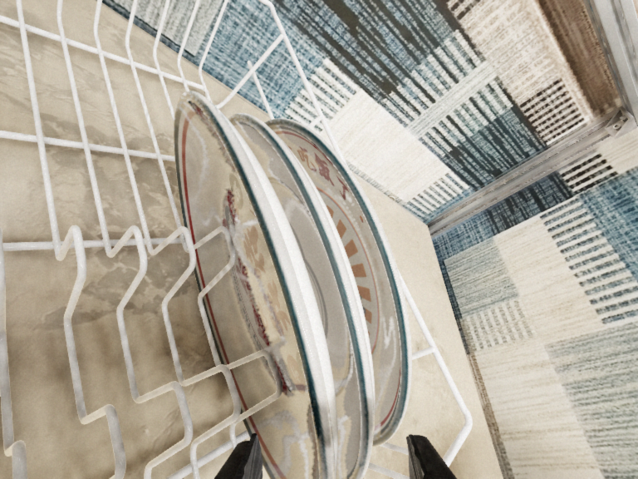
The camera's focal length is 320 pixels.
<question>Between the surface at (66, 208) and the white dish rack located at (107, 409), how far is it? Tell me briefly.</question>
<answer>Best guess: 0.17 meters.</answer>
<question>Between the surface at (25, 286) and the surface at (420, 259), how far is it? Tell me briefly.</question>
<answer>Best guess: 0.53 meters.</answer>
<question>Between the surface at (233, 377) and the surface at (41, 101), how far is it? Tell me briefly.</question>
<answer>Best guess: 0.26 meters.</answer>
